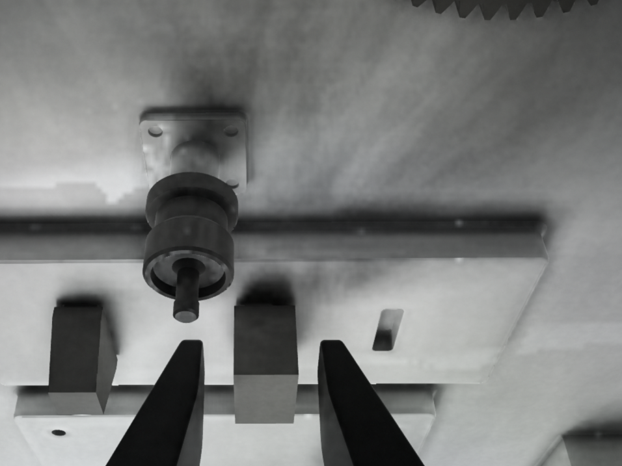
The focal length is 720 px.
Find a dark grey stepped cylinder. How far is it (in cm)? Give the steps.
Pixel: (202, 224)
Endpoints: (186, 322), (193, 172)
Apparent size = sqrt((193 - 186)^2 + (322 - 172)^2) = 150 px
True size ≈ 2.3 cm
Distance = focal length * true size / apparent size = 720 * 2.3 / 150 = 11.0 cm
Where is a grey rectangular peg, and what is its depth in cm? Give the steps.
Pixel: (256, 388)
Endpoints: (233, 364), (297, 364)
Apparent size = 297 - 233 = 64 px
True size ≈ 1.2 cm
Distance = focal length * true size / apparent size = 720 * 1.2 / 64 = 13.5 cm
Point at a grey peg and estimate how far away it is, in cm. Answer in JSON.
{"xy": [79, 335], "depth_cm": 14.3}
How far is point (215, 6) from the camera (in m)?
0.10
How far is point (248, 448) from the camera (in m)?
0.20
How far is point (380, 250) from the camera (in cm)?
13.6
